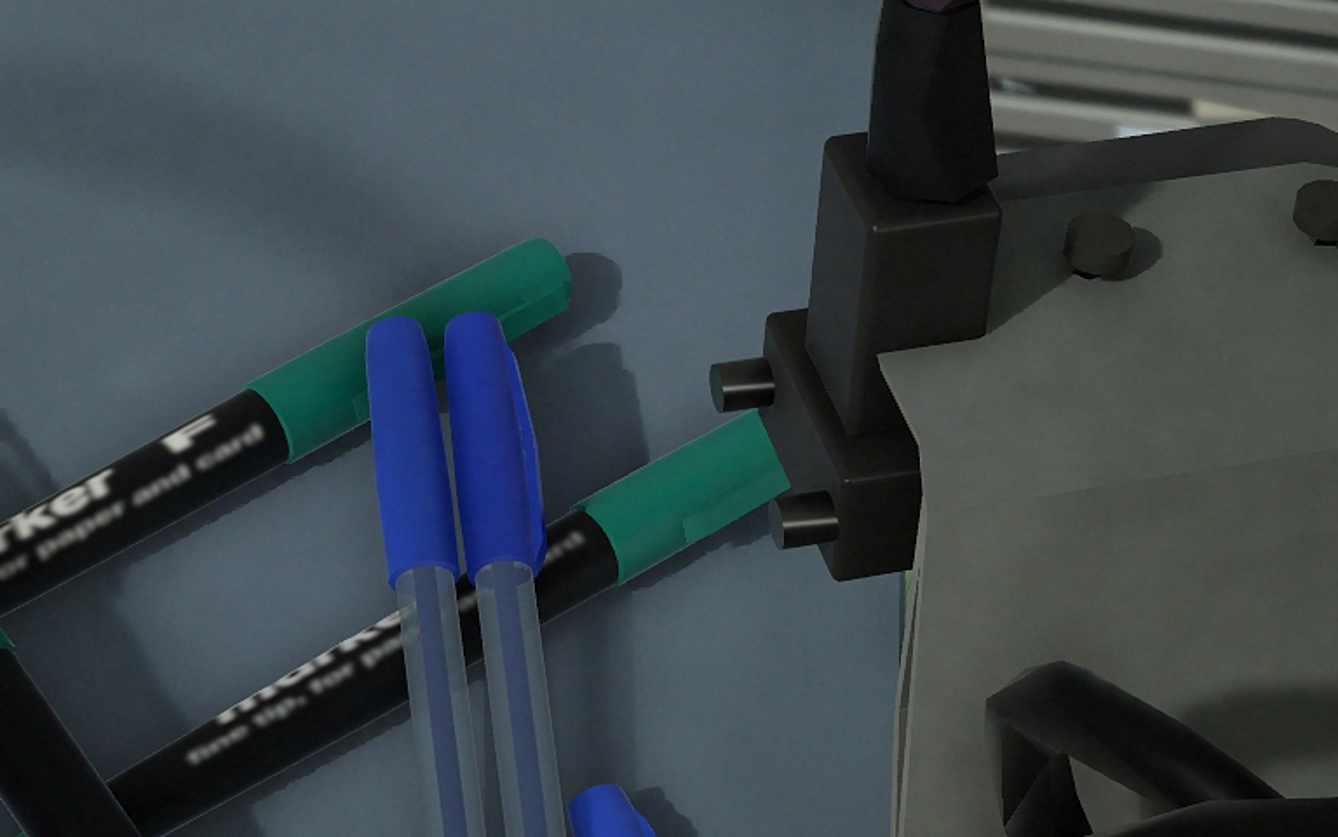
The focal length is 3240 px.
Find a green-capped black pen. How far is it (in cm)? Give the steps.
Pixel: (317, 705)
Endpoints: (250, 695), (290, 766)
Size in the image = √((290 − 250)² + (766 − 695)²) = 81 px
Real size ≈ 1.0 cm
Depth = focal length × real size / size in the image = 3240 × 1.0 / 81 = 40.0 cm
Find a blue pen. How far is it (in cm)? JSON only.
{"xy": [459, 813], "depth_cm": 40.0}
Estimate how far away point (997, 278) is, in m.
0.258
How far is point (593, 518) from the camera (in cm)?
43.5
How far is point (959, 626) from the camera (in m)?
0.241
